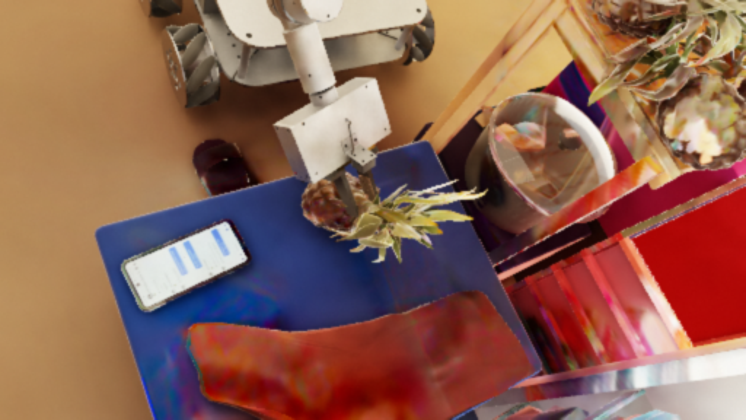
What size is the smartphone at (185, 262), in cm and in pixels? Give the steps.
Actual size ≈ 16.9 cm
Edge pixels: (131, 288), (241, 236)
Apparent size = sqrt((241 - 131)^2 + (288 - 236)^2) = 122 px
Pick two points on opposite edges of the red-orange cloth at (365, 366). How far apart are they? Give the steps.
Actual size ≈ 49.5 cm
Edge pixels: (199, 387), (521, 347)
Apparent size = sqrt((521 - 199)^2 + (387 - 347)^2) = 324 px
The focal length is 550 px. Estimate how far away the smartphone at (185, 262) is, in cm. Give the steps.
Distance from the camera = focal length * actual size / apparent size = 550 * 16.9 / 122 = 76.2 cm
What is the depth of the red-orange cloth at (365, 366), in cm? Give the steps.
Distance from the camera = focal length * actual size / apparent size = 550 * 49.5 / 324 = 84.0 cm
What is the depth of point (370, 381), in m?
0.796
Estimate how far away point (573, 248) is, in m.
1.246
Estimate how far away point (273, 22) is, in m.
1.150
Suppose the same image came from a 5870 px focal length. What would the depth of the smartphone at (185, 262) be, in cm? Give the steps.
Distance from the camera = focal length * actual size / apparent size = 5870 * 16.9 / 122 = 813.1 cm
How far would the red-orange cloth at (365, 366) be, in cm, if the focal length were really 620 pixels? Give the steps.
Distance from the camera = focal length * actual size / apparent size = 620 * 49.5 / 324 = 94.7 cm
